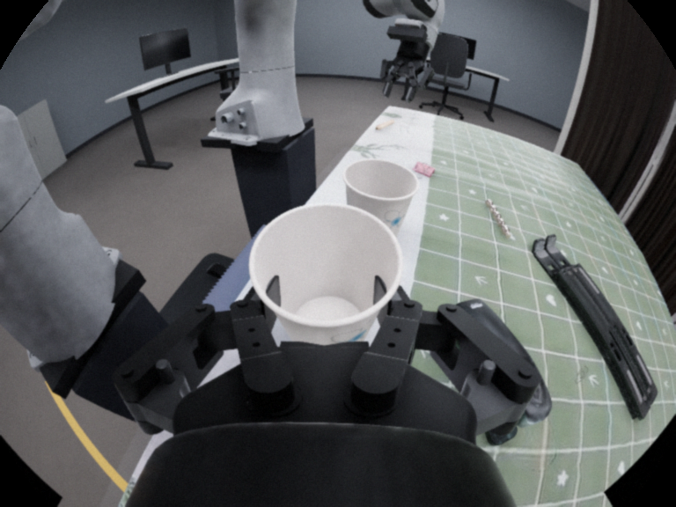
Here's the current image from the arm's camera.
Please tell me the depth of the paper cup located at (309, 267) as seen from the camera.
Approx. 17.4cm
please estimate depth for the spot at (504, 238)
Approx. 30.4cm
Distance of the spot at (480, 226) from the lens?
Approx. 32.0cm
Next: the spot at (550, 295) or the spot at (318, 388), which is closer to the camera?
The spot at (318, 388)
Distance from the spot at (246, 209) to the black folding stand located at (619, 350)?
Approx. 74.8cm
